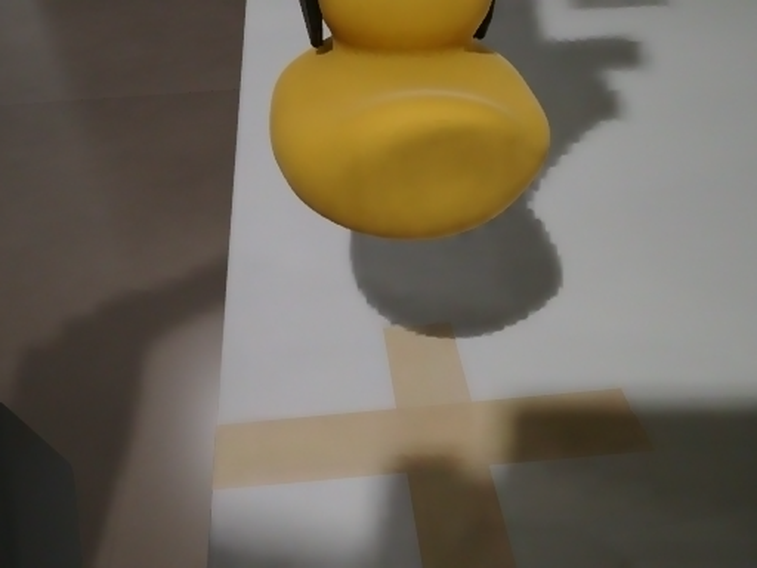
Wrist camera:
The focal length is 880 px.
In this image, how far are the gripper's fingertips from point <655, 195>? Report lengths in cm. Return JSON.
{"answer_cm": 29.1}
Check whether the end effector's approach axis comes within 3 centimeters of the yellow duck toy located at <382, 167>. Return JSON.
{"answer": true}
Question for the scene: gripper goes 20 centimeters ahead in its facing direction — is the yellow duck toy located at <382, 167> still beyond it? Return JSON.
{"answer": false}
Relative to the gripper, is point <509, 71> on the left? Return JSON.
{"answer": false}
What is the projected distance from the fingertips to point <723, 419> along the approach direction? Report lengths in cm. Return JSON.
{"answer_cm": 16.6}
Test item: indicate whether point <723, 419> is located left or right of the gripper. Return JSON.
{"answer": "right"}
